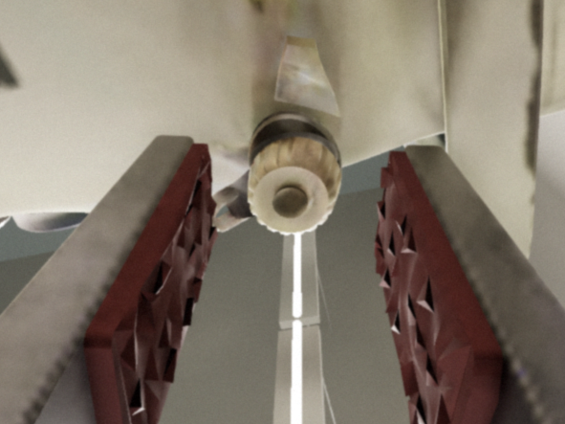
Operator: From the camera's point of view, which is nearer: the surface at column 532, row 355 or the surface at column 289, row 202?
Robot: surface at column 532, row 355
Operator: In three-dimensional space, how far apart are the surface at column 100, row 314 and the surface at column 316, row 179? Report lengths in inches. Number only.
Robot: 1.8
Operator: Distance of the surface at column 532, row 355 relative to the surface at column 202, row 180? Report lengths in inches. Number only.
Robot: 1.7
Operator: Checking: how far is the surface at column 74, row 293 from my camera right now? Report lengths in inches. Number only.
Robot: 1.5
